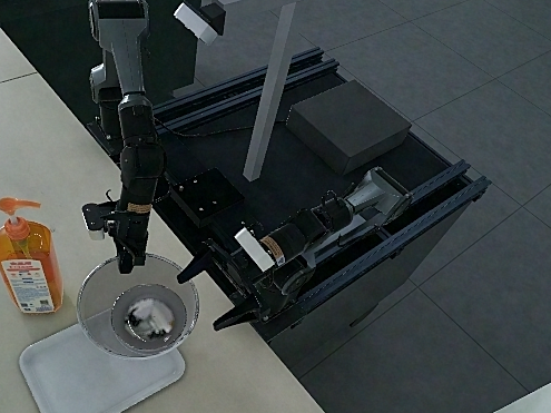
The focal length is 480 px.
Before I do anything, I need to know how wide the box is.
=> roughly 0.245m
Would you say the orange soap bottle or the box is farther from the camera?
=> the box
